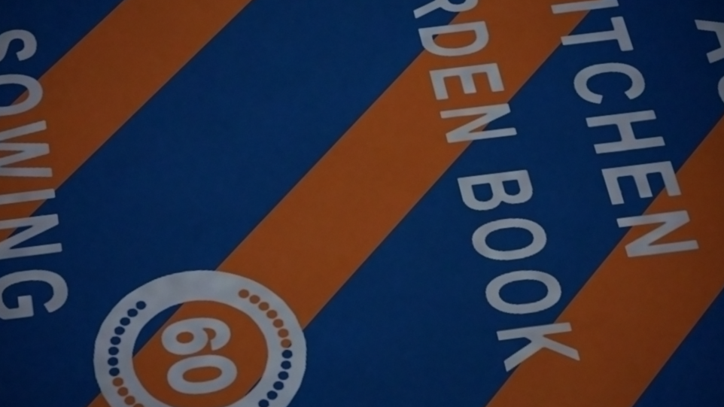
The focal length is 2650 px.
How far is it from the surface at <689, 276> over to the surface at <366, 119>? (Unit: cm) Answer in JSON.

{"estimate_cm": 7.1}

Let me know the depth of the surface at <120, 260>. (Unit: cm) Answer in JSON.

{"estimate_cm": 48.9}

Quick one: depth of the surface at <469, 371>? (Unit: cm) Answer in JSON.

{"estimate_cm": 47.4}

Guess how far the surface at <443, 7> is from the lens. (Unit: cm) Answer in JSON.

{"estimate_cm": 53.3}

Estimate how far from the lens the surface at <366, 119> is. (Unit: cm) Answer in JSON.

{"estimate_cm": 51.3}

i need the depth for the surface at <129, 338>
(Unit: cm) Answer in JSON.

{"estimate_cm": 47.7}

What depth does the camera see the surface at <517, 214> at? (Unit: cm) Answer in JSON.

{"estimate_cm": 49.8}

